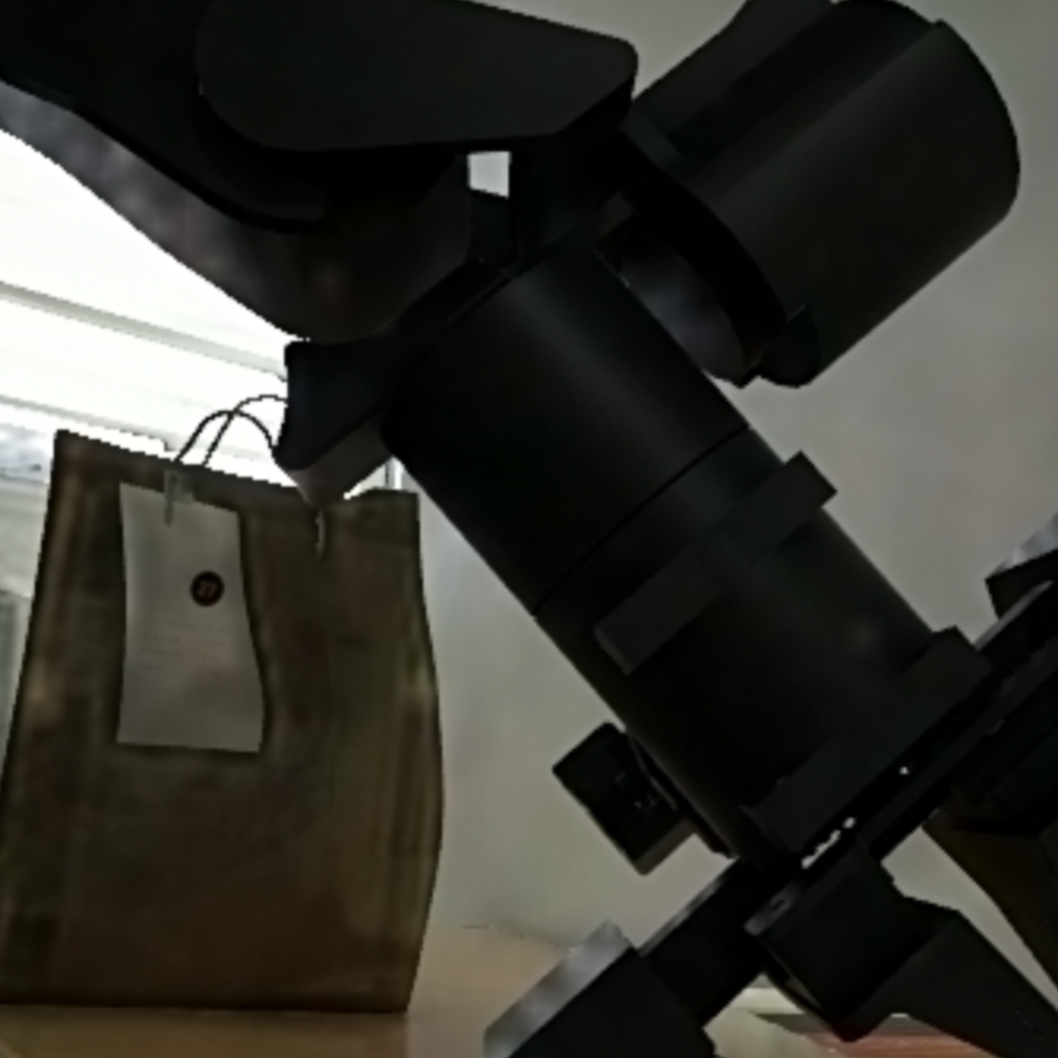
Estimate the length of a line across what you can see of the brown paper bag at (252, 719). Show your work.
Physical span ≈ 24.6 cm
Edges: (19, 681), (441, 750)
Span in pixels = √((441 - 19)² + (750 - 681)²) = 428 px
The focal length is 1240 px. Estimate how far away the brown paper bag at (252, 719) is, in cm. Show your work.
Distance = focal length × physical span / span in pixels = 1240 × 24.6 / 428 = 71.3 cm
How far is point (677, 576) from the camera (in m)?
0.214
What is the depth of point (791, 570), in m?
0.218
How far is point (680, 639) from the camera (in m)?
0.217
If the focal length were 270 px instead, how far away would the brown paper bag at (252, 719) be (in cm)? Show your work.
Distance = focal length × physical span / span in pixels = 270 × 24.6 / 428 = 15.5 cm
